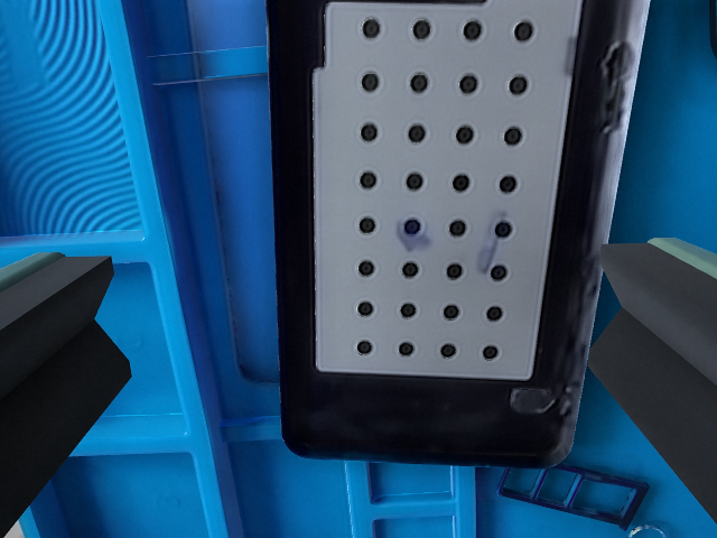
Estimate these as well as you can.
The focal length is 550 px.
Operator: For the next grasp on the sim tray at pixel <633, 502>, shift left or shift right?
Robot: right
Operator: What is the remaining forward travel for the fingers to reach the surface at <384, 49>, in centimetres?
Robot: 2.1
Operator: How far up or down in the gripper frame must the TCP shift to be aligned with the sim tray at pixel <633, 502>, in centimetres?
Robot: 7.1 down
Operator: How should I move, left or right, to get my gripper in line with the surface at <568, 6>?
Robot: right
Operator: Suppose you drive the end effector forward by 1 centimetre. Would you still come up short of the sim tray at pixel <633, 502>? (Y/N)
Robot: Y
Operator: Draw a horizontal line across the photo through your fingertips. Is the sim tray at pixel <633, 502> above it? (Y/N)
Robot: N
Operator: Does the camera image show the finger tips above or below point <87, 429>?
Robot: above
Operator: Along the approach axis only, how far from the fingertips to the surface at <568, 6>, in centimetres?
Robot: 2.0
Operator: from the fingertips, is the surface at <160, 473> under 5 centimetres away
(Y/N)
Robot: N
